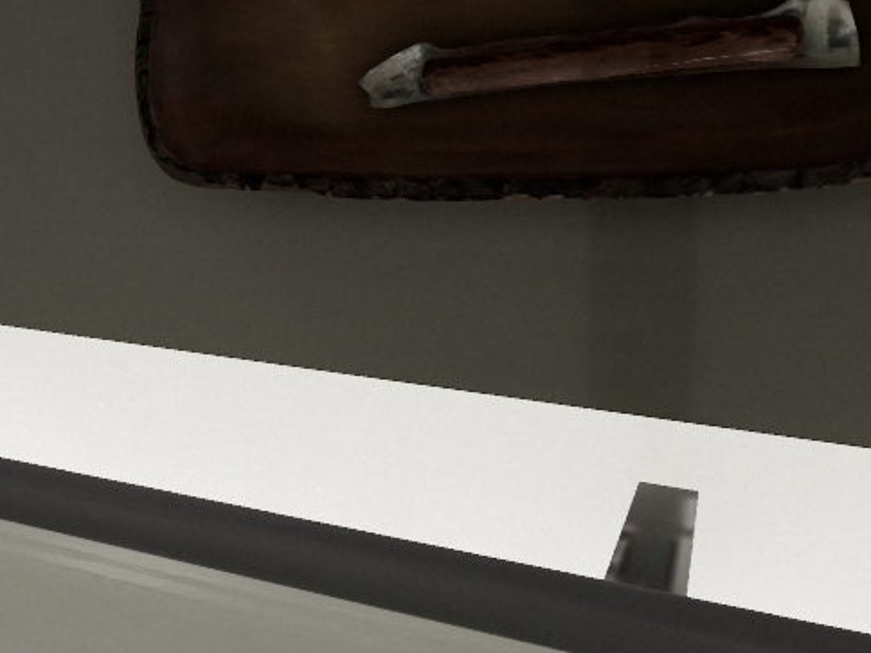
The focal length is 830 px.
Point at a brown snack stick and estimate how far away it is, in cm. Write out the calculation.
Location: (409, 72)
Opposite edges: (367, 72), (856, 28)
Apparent size = sqrt((856 - 367)**2 + (72 - 28)**2) = 491 px
Real size ~ 24.9 cm
Distance = focal length * real size / apparent size = 830 * 24.9 / 491 = 42.1 cm
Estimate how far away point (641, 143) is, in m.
0.433
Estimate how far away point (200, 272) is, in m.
0.559
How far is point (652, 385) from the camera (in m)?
0.469
